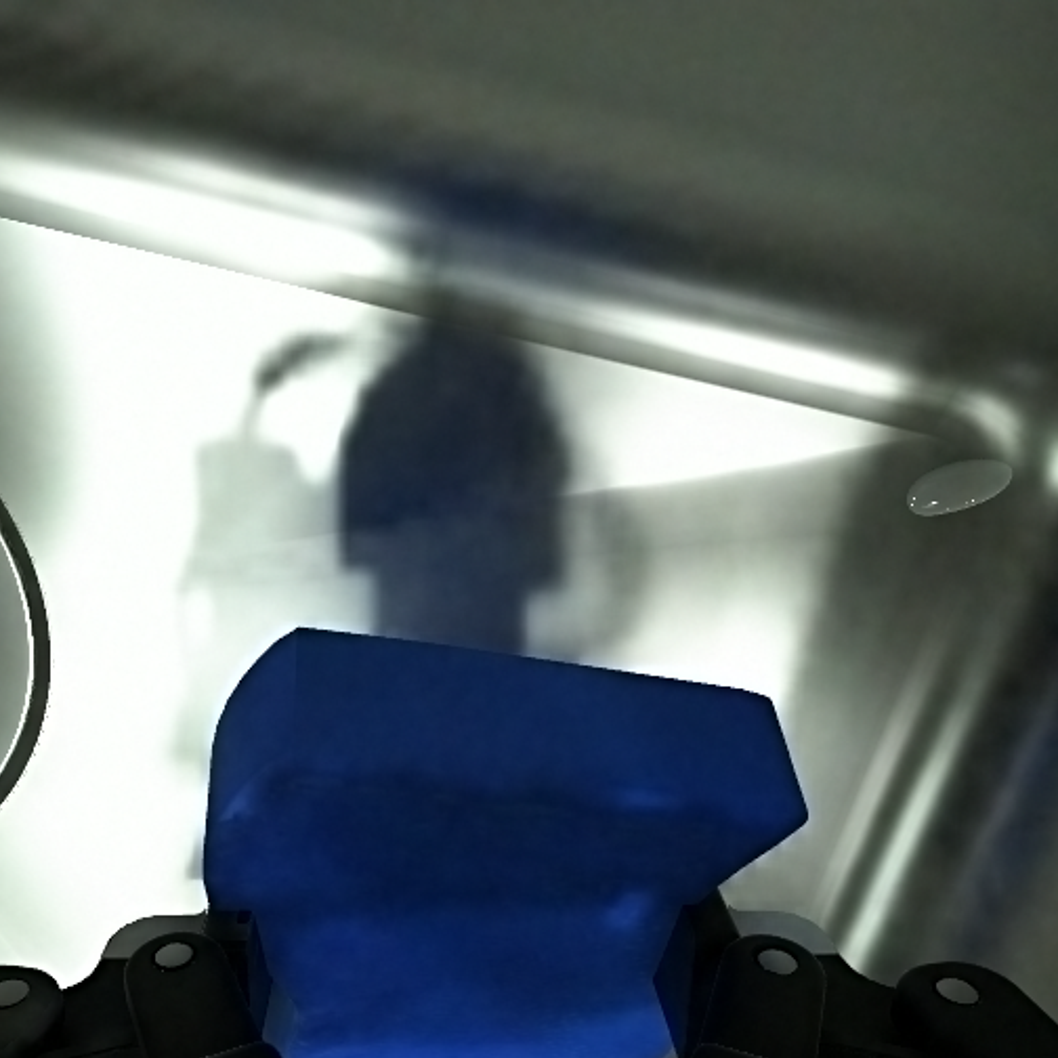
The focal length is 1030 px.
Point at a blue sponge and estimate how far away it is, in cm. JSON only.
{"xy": [483, 788], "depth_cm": 11.4}
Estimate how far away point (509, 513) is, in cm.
19.8
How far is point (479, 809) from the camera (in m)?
0.118
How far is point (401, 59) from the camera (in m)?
0.142
